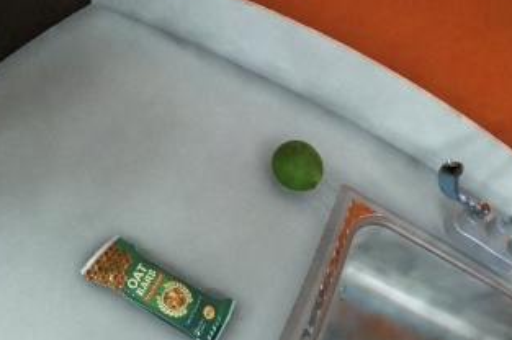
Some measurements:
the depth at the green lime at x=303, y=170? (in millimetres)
385 mm

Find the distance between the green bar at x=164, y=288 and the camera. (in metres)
0.306 m

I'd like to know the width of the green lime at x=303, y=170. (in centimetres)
5.8 cm

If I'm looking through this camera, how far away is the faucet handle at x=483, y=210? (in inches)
15.7 in

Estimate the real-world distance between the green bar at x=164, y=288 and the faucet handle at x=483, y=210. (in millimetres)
397 mm

